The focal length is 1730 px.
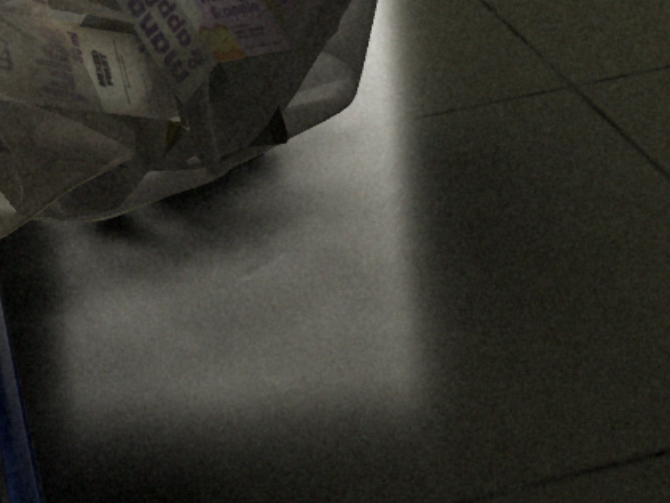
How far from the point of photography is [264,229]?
3.564ft

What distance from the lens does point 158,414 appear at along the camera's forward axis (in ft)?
3.03

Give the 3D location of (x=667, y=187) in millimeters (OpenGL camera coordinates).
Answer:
(208, 41, -1104)

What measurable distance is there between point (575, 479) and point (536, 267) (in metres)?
0.20

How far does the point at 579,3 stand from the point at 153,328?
528 mm

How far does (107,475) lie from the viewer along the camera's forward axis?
88.0 centimetres

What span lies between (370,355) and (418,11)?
0.48 meters

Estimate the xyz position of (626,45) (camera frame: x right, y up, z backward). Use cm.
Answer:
(21.5, 15.2, -129.1)

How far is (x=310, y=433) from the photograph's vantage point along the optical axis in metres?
0.90

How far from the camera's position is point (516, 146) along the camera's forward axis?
1.16 meters

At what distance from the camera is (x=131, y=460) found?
889 millimetres

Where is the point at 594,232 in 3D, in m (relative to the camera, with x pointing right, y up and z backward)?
(0.156, 0.012, -1.062)

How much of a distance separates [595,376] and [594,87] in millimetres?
353

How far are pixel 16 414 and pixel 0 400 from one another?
1.3 cm

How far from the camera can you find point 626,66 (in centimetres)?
126.0

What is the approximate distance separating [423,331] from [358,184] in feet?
0.58

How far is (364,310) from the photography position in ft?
3.28

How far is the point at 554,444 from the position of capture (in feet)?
2.90
